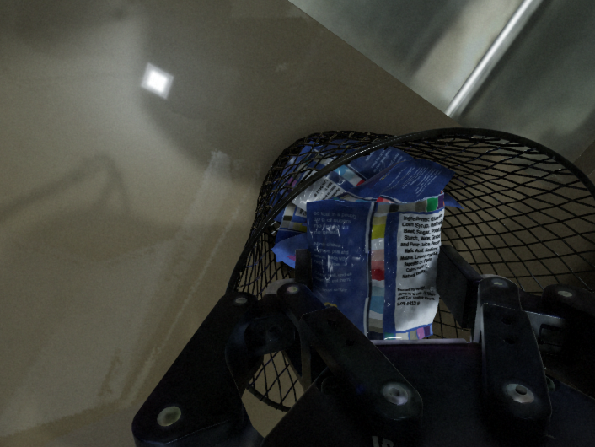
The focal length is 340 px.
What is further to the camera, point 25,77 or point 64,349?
point 64,349

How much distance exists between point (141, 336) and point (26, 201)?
0.439 feet

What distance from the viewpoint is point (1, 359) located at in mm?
268

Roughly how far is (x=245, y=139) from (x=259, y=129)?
11 mm

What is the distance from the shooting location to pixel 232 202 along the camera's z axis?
0.24 meters

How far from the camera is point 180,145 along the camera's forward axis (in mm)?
214

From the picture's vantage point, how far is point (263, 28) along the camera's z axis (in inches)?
7.59

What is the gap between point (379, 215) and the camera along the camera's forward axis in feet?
0.49

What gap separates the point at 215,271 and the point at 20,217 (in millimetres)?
132

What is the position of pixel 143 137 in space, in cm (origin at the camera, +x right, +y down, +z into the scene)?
(-9.6, -5.4, 20.9)

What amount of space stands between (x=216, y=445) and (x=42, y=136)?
21.0 cm

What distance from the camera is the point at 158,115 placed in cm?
20.4

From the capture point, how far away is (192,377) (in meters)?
0.08

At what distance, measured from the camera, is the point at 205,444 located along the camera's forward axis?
0.07 m

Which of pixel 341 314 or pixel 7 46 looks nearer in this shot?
pixel 341 314

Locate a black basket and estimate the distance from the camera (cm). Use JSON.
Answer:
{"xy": [424, 135], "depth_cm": 12.0}

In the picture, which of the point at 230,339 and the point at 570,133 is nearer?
the point at 230,339

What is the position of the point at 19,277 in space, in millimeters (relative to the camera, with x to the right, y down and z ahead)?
(-199, 38, 238)
